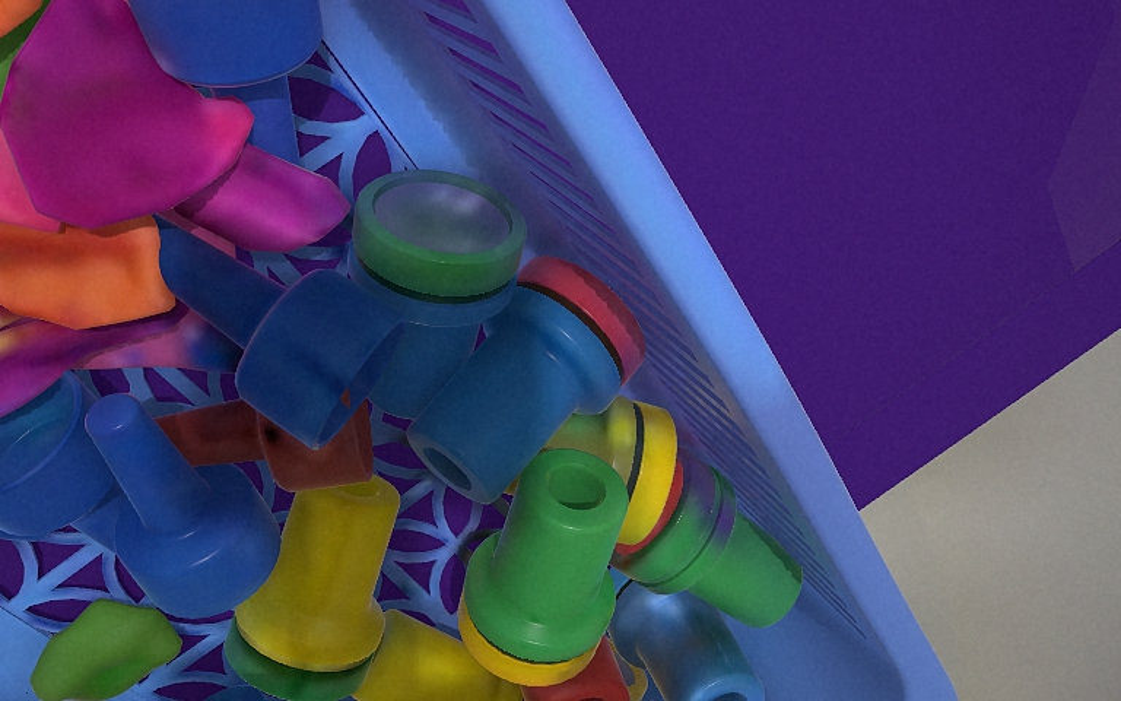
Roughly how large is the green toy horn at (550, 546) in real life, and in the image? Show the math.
Actual span ≈ 3.5 cm
Edge pixels: (517, 683), (575, 450)
Span in the image = √((575 − 517)² + (683 − 450)²) = 240 px
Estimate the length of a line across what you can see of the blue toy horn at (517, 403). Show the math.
Actual span ≈ 3.5 cm
Edge pixels: (456, 490), (604, 283)
Span in the image = √((604 − 456)² + (490 − 283)²) = 254 px
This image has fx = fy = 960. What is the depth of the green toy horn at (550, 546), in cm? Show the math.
Distance from the camera = focal length × actual span ÷ span in the image = 960 × 3.5 ÷ 240 = 14.0 cm
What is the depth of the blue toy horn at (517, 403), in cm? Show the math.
Distance from the camera = focal length × actual span ÷ span in the image = 960 × 3.5 ÷ 254 = 13.2 cm
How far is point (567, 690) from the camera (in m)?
0.14
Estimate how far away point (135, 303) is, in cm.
11.5
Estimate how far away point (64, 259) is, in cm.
11.1
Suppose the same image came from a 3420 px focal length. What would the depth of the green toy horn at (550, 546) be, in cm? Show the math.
Distance from the camera = focal length × actual span ÷ span in the image = 3420 × 3.5 ÷ 240 = 49.9 cm
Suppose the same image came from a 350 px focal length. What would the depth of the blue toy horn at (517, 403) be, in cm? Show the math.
Distance from the camera = focal length × actual span ÷ span in the image = 350 × 3.5 ÷ 254 = 4.8 cm
